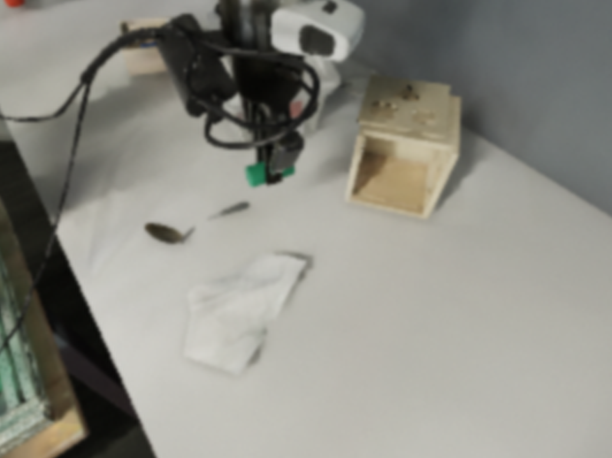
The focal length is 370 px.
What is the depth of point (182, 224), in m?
0.615
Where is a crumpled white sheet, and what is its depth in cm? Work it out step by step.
Pixel: (215, 316)
Edge pixels: (201, 361), (260, 253)
Span in the image = sqrt((260 - 201)^2 + (361 - 253)^2) = 123 px
Actual span: about 18.0 cm
Distance from the camera = focal length * actual span / span in the image = 370 * 18.0 / 123 = 54.1 cm
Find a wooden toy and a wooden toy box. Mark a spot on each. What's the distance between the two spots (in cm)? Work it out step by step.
Wooden toy: at (387, 86), depth: about 59.4 cm
Wooden toy box: at (387, 166), depth: about 67.9 cm
Difference across the image: about 11.5 cm
Depth difference = 67.9 - 59.4 = 8.5 cm
Total distance = sqrt(difference across the image^2 + depth difference^2) = sqrt(11.5^2 + 8.5^2) = 14.3 cm
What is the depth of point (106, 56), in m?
0.385
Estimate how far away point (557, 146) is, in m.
0.633
